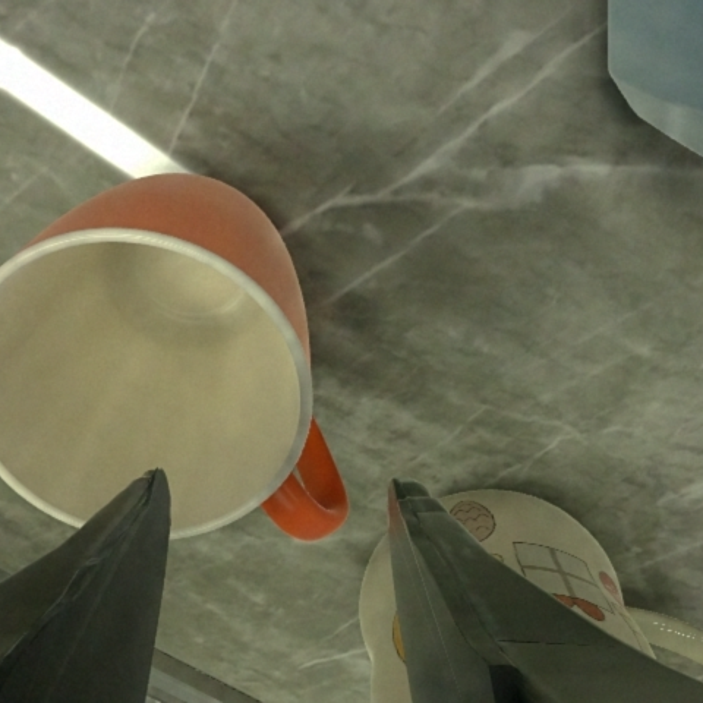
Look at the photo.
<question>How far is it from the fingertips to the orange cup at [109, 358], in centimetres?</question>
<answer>12.1 centimetres.</answer>
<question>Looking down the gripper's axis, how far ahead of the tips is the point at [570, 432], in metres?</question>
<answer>0.095 metres.</answer>
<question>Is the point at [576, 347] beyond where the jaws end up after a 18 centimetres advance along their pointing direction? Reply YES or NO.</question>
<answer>NO.</answer>
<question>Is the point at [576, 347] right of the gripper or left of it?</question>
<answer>Right.</answer>
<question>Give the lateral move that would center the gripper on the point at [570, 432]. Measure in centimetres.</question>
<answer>11.5 centimetres right.</answer>
